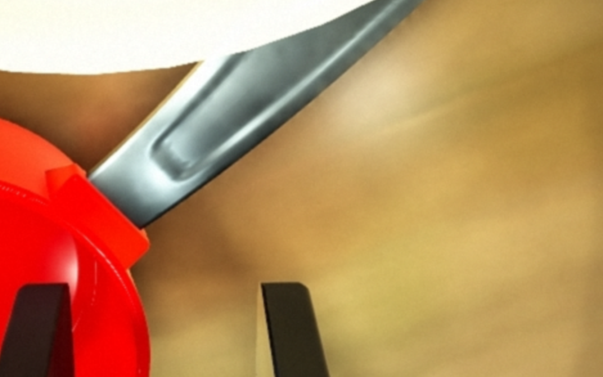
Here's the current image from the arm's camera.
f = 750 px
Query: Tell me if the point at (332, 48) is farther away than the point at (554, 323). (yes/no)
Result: no
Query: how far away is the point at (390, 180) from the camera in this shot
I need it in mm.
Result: approx. 134 mm
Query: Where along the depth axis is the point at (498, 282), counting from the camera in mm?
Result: approx. 149 mm
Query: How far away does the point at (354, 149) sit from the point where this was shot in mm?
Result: approx. 130 mm
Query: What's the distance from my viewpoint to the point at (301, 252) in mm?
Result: approx. 139 mm
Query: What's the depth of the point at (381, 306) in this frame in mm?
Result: approx. 148 mm
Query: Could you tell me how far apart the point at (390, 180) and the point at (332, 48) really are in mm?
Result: approx. 38 mm
